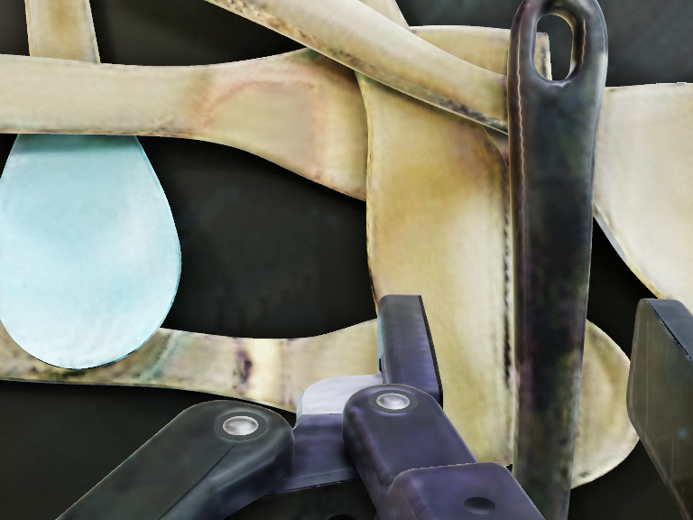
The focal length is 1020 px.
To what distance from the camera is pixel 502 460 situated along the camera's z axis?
31.3 centimetres

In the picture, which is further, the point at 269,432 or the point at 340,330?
the point at 340,330

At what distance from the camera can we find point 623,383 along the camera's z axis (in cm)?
32.4

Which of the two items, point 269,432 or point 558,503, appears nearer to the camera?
point 269,432

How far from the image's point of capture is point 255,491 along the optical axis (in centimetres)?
11.1

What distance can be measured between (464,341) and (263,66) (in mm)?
108

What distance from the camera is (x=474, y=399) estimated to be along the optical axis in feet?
1.042

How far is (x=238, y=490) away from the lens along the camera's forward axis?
108 mm

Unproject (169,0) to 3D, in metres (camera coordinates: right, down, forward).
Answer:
(-0.059, -0.086, 0.339)

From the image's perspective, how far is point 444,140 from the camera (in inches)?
12.76

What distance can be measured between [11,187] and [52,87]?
34 mm

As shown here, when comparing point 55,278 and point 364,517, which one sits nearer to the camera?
point 364,517

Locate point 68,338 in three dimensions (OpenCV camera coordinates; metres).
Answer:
(-0.082, 0.023, 0.301)

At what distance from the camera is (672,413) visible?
0.148 meters

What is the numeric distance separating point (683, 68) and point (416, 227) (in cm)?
11.2

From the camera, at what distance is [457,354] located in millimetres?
320

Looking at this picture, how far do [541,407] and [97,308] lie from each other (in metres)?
0.136

